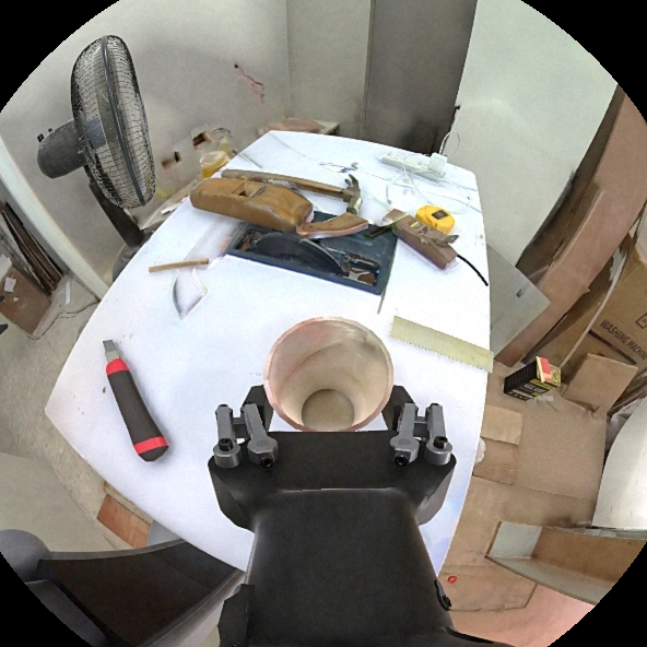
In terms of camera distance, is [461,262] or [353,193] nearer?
[461,262]

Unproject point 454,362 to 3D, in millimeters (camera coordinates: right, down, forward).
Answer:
(165, 48, 308)

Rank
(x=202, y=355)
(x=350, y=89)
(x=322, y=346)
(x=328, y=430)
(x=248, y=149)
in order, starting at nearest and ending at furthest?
(x=322, y=346) < (x=328, y=430) < (x=202, y=355) < (x=248, y=149) < (x=350, y=89)

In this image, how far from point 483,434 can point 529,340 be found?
0.459 meters

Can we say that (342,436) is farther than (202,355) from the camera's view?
No

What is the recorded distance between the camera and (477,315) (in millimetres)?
343

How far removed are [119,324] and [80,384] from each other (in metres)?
0.117

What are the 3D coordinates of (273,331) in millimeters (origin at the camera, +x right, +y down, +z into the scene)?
(-61, 10, 326)

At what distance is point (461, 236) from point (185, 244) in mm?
490

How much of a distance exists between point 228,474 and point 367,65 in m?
1.491

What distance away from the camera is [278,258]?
15.74 inches

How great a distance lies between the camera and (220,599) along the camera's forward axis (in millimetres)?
276

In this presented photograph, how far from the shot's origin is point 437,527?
212 millimetres

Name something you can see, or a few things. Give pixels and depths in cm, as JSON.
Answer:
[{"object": "brown wooden hand plane", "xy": [234, 200], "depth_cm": 38.8}, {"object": "cup", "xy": [303, 367], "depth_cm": 20.9}, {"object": "white power strip", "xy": [422, 172], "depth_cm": 50.8}]

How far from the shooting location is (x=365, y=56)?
0.773 metres

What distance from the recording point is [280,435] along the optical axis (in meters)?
0.104

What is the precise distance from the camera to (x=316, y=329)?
177 mm

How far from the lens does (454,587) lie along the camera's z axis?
626mm
